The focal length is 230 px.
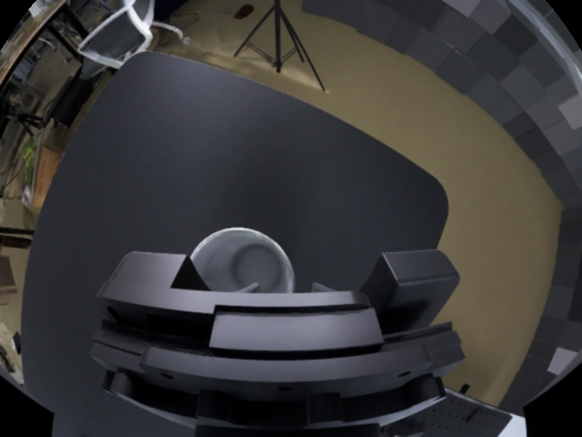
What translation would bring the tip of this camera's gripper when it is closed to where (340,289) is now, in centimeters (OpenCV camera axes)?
(6.7, 4.3, 12.5)

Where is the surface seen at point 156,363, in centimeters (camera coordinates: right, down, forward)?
(-2.1, 2.3, 2.7)

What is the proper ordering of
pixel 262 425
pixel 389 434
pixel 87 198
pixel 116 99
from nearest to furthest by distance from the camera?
pixel 262 425
pixel 389 434
pixel 87 198
pixel 116 99

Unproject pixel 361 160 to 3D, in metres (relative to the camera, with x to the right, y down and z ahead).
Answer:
(0.098, -0.081, 0.306)

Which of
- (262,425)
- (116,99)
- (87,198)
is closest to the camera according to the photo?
(262,425)

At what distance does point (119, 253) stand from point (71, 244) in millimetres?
131

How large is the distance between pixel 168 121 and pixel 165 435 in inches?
21.60

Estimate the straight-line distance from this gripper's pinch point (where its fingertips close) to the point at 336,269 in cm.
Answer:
14.3

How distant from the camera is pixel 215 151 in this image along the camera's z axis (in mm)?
301

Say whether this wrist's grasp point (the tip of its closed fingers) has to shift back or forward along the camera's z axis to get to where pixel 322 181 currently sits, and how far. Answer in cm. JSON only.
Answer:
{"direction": "forward", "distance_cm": 14.1}

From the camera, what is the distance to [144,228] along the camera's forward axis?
0.29 metres

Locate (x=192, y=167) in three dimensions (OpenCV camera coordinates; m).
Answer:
(-0.138, -0.072, 0.298)

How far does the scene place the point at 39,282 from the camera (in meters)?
0.26

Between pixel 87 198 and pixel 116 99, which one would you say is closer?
pixel 87 198

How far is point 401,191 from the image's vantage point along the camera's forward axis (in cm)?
30.2

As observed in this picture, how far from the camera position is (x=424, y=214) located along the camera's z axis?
0.30 m

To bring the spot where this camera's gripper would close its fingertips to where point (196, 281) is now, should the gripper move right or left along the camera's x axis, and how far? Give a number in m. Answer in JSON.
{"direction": "left", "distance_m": 0.021}

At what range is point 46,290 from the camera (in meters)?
0.26

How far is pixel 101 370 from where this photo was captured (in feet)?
0.82

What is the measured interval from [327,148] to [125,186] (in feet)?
1.01

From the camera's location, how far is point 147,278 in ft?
0.14

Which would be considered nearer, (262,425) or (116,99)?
(262,425)

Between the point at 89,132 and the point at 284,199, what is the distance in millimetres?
402

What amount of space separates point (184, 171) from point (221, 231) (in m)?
0.18

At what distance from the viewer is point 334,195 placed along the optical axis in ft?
0.98

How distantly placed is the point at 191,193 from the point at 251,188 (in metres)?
0.08

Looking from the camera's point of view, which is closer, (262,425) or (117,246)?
(262,425)
